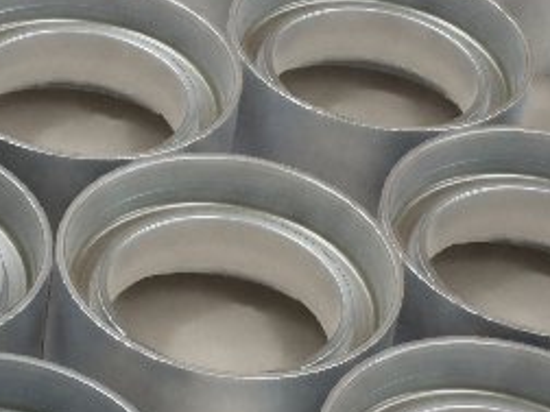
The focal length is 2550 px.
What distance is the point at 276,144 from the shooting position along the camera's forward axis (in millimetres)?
564

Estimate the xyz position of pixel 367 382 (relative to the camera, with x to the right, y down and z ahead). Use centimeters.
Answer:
(1.8, 3.4, 49.2)

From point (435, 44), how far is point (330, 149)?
0.189 feet

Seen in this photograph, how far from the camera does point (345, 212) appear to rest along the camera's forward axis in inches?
20.88

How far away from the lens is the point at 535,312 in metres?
0.561

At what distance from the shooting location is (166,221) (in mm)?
530

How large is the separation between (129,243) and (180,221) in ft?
0.044

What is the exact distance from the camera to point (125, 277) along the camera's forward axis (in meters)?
0.529

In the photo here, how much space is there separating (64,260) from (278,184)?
5.7 cm

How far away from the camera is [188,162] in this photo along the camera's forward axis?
534mm

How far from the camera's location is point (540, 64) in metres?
0.632

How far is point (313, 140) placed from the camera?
55.8cm

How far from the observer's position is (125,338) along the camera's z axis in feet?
1.594

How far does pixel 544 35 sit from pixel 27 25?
0.130 metres

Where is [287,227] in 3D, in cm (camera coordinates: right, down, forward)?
(0.2, 0.5, 53.3)

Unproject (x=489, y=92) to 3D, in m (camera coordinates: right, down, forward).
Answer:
(0.049, -0.026, 0.589)
